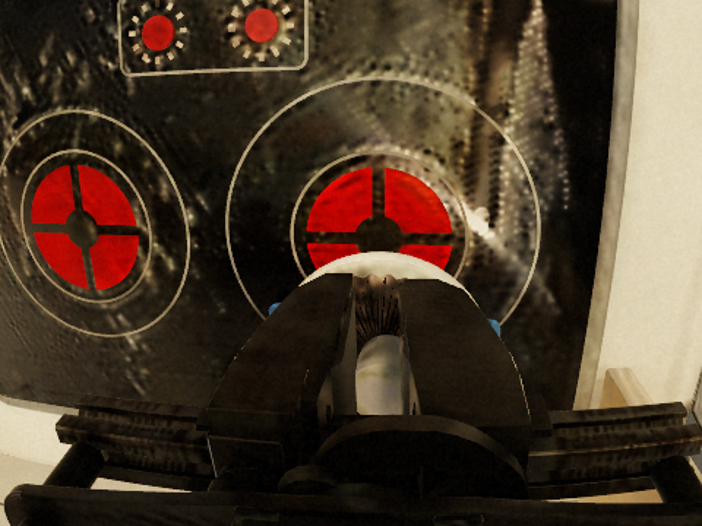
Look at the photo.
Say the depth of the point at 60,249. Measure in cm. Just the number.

21.2

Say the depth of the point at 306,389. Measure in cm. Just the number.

8.0

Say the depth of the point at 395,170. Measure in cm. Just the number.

18.7

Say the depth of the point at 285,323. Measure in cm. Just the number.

9.8

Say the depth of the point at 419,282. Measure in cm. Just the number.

11.4

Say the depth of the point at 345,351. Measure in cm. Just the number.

9.4

